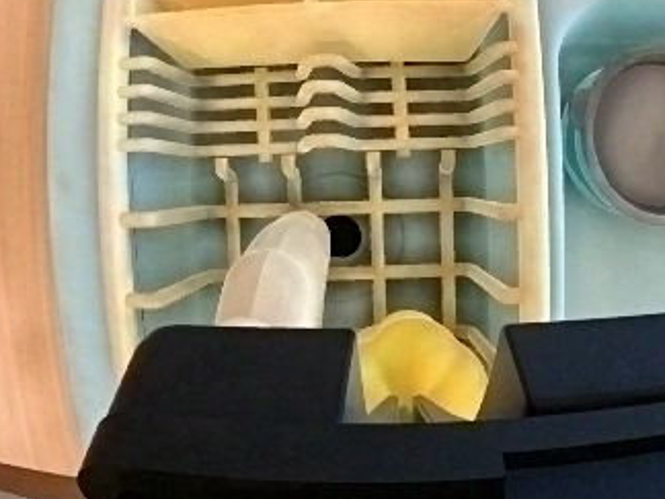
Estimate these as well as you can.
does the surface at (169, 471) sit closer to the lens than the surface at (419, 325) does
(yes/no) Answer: Yes.
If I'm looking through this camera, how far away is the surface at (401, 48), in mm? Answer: The camera is 179 millimetres from the surface at (401, 48).
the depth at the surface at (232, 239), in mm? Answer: It's 216 millimetres away.
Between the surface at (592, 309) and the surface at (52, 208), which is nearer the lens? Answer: The surface at (52, 208), it seems.
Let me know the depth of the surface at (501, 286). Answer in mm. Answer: The surface at (501, 286) sits about 164 millimetres away.
